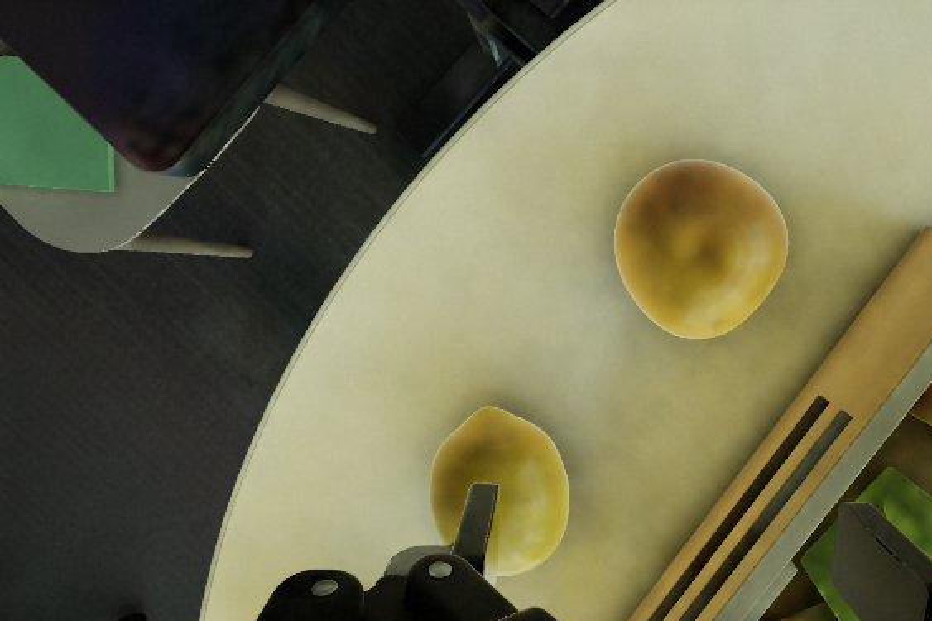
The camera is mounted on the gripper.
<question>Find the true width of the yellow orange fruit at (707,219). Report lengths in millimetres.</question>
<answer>58 millimetres</answer>
